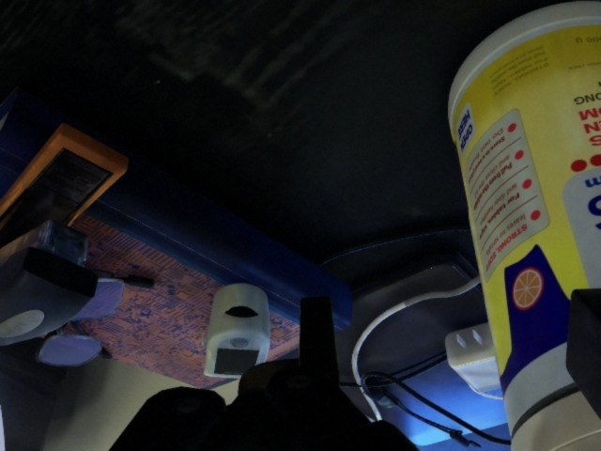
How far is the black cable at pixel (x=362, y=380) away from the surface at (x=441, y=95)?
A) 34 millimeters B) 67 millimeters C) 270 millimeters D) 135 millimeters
C
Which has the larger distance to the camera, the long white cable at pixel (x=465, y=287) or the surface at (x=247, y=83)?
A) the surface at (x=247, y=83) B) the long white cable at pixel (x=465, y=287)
B
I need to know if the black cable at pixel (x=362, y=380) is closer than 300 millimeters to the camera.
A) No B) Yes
A
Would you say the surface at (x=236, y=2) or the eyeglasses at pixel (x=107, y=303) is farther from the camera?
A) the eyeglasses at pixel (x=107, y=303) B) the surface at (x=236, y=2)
A
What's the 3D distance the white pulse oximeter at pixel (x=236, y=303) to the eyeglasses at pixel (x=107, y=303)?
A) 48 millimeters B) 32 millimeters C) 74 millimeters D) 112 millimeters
C
